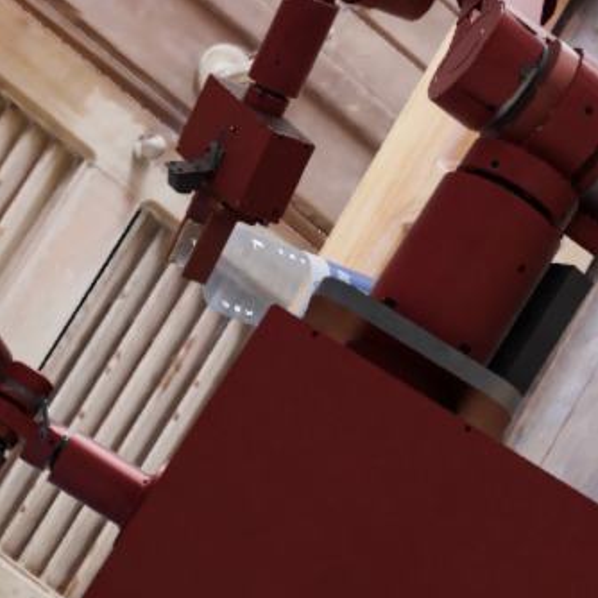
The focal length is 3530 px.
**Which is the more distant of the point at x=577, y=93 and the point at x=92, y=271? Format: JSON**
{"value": "point at x=92, y=271"}

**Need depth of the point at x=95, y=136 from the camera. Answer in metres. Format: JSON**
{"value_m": 3.37}

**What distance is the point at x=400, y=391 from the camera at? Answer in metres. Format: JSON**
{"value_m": 2.27}

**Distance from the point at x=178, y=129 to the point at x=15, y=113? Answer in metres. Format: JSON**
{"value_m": 0.17}

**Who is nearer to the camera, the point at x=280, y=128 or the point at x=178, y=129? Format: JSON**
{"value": "point at x=280, y=128"}

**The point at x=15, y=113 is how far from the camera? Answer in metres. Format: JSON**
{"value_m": 3.34}

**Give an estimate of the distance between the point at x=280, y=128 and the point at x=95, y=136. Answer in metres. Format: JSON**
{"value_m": 0.51}

